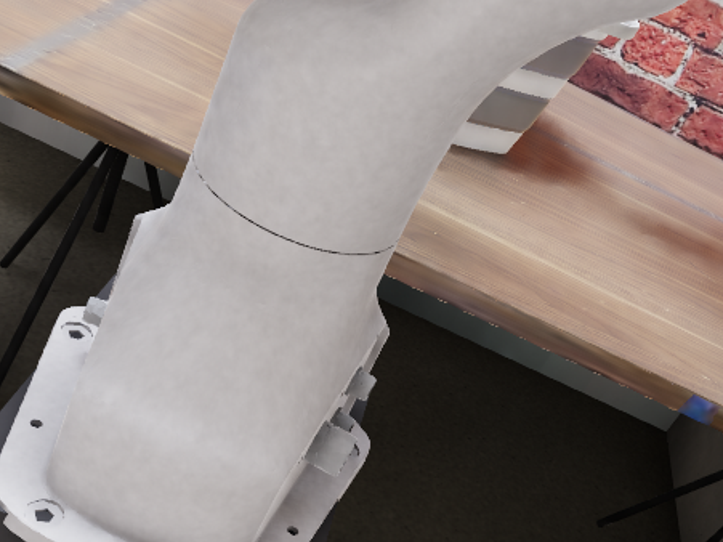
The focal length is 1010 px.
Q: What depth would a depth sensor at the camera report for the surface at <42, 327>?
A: Along the camera's viewing axis, the surface at <42, 327> is 1.96 m out.
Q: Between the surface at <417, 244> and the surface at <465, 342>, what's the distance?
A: The distance of the surface at <417, 244> from the surface at <465, 342> is about 1.67 m.
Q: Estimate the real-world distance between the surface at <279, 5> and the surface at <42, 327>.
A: The segment joining the surface at <279, 5> and the surface at <42, 327> has a length of 1.62 m.
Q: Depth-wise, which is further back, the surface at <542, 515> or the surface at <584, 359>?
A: Comparing the surface at <542, 515> with the surface at <584, 359>, the object at greater depth is the surface at <542, 515>.
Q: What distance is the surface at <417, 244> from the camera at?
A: Seen from the camera, the surface at <417, 244> lies at a depth of 0.87 m.
